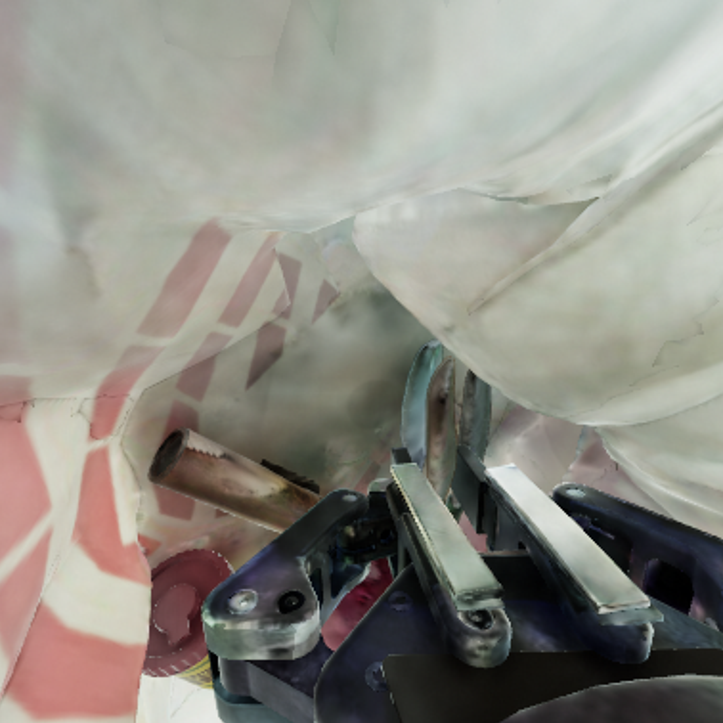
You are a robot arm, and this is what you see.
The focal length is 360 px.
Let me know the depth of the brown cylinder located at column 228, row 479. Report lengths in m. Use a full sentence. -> From where the picture was taken, the brown cylinder located at column 228, row 479 is about 0.145 meters away.
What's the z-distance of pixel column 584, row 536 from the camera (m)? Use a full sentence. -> From the viewpoint of this photo, pixel column 584, row 536 is 0.078 meters away.
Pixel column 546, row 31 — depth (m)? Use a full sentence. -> Seen from the camera, pixel column 546, row 31 lies at a depth of 0.028 meters.
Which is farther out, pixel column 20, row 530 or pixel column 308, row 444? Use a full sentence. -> Of pixel column 20, row 530 and pixel column 308, row 444, the one with the larger depth is pixel column 308, row 444.
